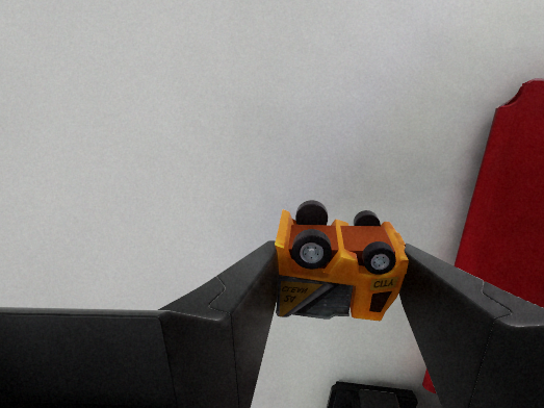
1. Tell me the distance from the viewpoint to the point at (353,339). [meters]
0.213 meters
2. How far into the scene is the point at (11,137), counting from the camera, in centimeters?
18.9 centimeters
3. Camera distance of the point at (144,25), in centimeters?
15.8 centimeters
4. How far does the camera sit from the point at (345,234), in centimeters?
10.6 centimeters
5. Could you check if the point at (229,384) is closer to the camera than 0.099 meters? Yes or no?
yes
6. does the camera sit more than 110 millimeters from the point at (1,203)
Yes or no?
yes
